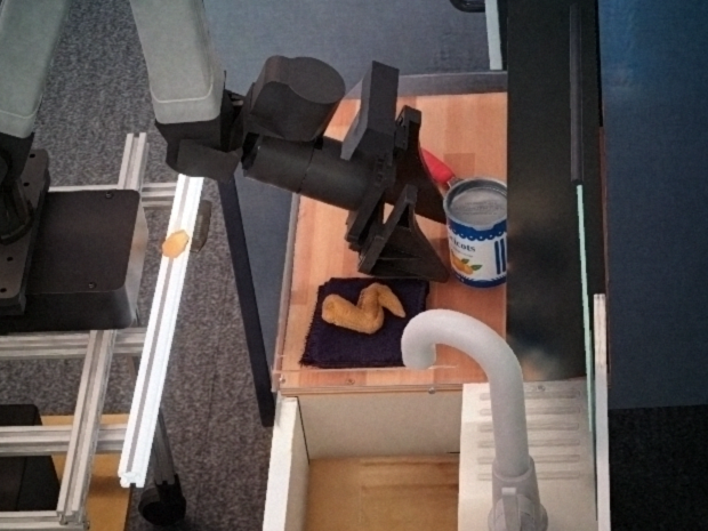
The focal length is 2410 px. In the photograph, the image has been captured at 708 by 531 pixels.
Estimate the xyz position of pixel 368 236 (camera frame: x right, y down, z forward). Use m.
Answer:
(0.013, -0.025, 2.139)

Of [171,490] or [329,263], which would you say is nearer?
[329,263]

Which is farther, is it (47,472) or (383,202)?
(47,472)

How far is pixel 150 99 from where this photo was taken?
3.247m

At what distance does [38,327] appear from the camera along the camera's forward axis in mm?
2189

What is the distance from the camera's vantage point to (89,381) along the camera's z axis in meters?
2.150

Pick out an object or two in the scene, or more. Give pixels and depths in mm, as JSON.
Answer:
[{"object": "tap spout", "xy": [505, 385], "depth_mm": 1843}, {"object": "golden brown chicken wing", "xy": [332, 304], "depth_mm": 2128}]

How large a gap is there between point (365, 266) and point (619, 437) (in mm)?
698

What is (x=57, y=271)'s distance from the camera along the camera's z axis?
2177 millimetres

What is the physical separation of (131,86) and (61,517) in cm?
130.8

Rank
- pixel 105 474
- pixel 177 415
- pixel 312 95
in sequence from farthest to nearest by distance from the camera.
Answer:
pixel 177 415 → pixel 105 474 → pixel 312 95

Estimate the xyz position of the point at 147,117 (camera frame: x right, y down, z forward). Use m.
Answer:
(-0.276, -0.199, 3.221)

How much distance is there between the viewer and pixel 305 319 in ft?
7.127

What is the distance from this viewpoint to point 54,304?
216.7 cm

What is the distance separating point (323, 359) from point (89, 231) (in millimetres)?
262

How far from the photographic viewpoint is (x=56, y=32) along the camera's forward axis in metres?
2.010

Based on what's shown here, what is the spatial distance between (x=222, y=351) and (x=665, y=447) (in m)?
0.548

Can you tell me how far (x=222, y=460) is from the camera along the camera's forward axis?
108.86 inches
